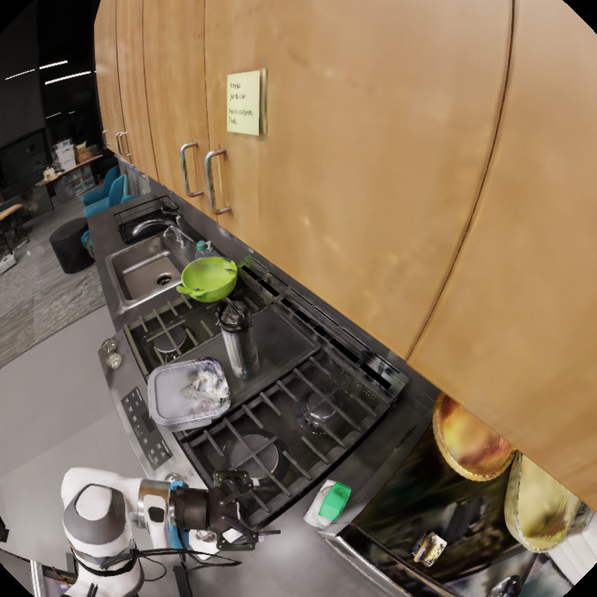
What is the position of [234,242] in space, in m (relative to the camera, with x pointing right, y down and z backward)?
(-0.279, -0.242, -1.159)

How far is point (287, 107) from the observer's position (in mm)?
234

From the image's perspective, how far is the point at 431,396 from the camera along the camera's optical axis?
65.5 centimetres

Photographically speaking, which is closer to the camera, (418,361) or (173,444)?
(418,361)

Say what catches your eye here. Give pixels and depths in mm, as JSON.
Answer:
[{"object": "plastic container", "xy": [193, 410], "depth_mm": 566}, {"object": "cabinet door", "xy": [110, 53], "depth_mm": 655}, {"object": "steel thermos", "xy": [240, 361], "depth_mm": 642}, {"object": "small box", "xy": [434, 546], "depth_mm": 237}]

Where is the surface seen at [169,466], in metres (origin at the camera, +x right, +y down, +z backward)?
(-0.317, 0.410, -0.534)

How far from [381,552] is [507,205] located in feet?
1.40

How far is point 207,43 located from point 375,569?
2.546 feet

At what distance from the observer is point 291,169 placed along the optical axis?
0.28 m

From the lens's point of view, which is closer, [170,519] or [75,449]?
[170,519]

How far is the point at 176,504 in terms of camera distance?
0.971 feet

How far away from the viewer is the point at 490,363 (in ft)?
0.62

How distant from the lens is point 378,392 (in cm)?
67.3

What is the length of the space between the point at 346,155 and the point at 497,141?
12.9 centimetres

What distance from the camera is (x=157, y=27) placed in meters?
0.33

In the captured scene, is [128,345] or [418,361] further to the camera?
[128,345]

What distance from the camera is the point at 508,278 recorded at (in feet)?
0.50

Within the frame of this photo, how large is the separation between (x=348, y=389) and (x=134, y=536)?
4.869 feet
